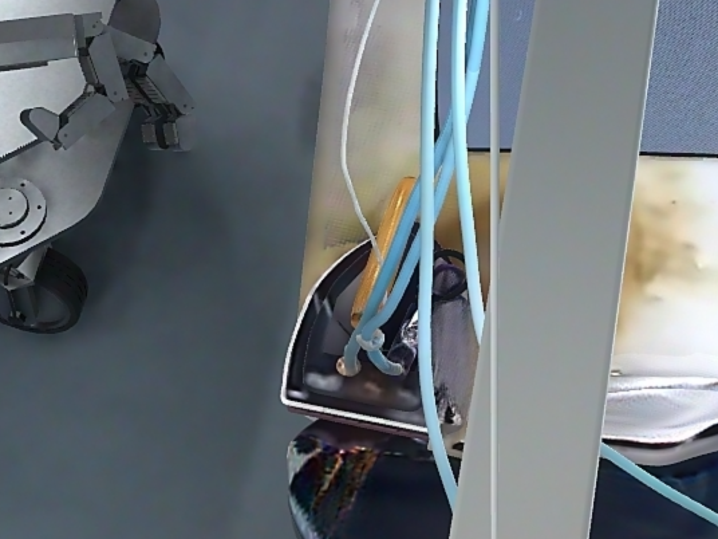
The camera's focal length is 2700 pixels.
### Depth estimate for pixel (24, 321), please.
3.08 m

### Work out whether pixel (142, 396) or pixel (714, 364) is the more distant one.
pixel (142, 396)

### So how far away from us is pixel (174, 89) in this picture?
2.12 m

### Estimate depth: pixel (705, 126).
2.38 m

### Estimate how far pixel (174, 89) lies from pixel (705, 126) in the physical scene.
0.52 m

